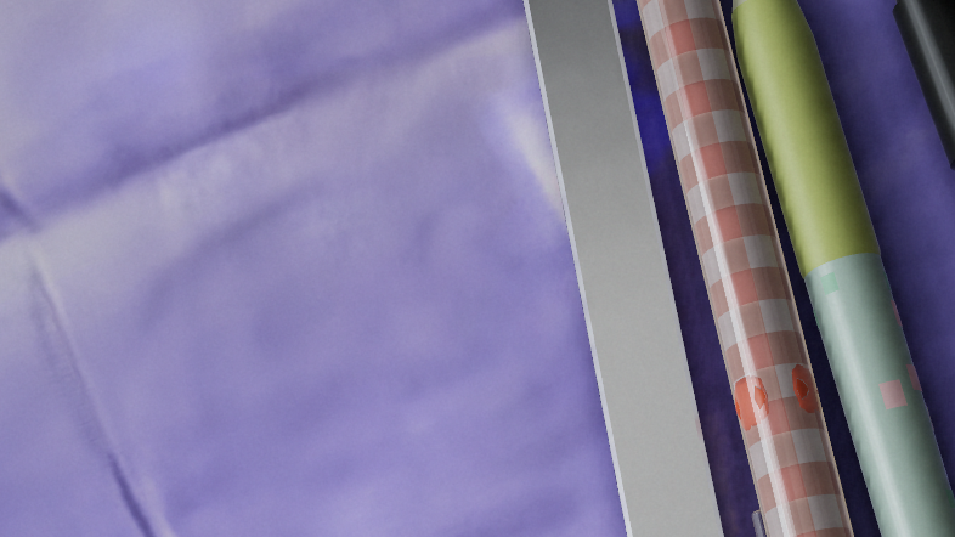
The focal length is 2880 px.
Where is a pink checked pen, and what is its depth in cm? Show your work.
Position in the image: (802, 454)
Edge pixels: (733, 401), (815, 380)
Size in pixels = √((815 − 733)² + (401 − 380)²) = 85 px
Physical size ≈ 1.0 cm
Depth = focal length × physical size / size in pixels = 2880 × 1.0 / 85 = 33.9 cm
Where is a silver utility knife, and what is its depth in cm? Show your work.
Position in the image: (619, 212)
Edge pixels: (599, 390), (689, 372)
Size in pixels = √((689 − 599)² + (390 − 372)²) = 92 px
Physical size ≈ 1.1 cm
Depth = focal length × physical size / size in pixels = 2880 × 1.1 / 92 = 34.4 cm
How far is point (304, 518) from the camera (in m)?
0.358
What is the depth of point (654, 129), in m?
0.367
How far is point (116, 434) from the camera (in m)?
0.362
